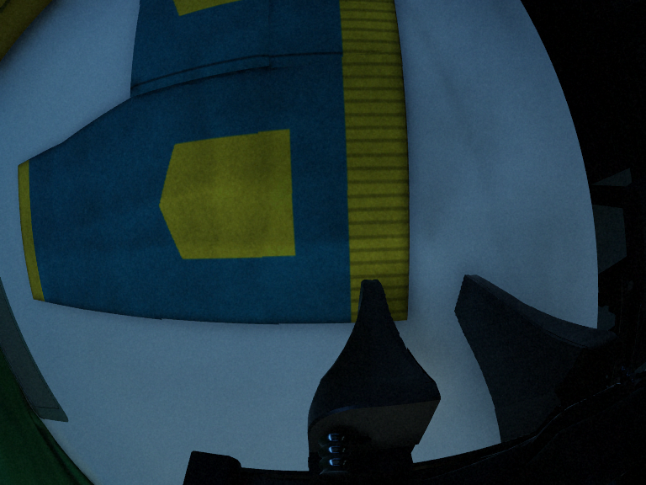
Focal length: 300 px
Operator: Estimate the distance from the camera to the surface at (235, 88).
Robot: about 14.1 cm
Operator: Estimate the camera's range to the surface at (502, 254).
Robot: about 15.4 cm
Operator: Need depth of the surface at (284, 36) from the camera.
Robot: about 13.2 cm
